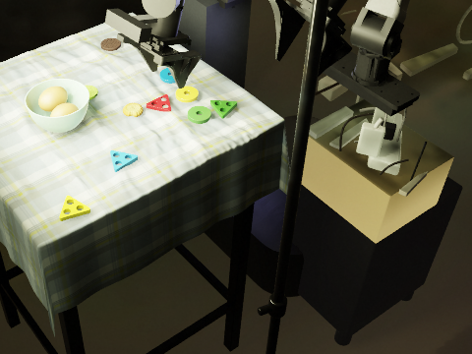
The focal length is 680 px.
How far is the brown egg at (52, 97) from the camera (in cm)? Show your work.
Actual size ≈ 5.8 cm
Opposite edges: (39, 106), (65, 89)
Size in pixels = sqrt((65 - 39)^2 + (106 - 89)^2) = 31 px
Depth = focal length * actual size / size in pixels = 680 * 5.8 / 31 = 127.2 cm
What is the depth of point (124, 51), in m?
1.457
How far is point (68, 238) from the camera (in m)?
1.091
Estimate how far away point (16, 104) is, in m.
1.327
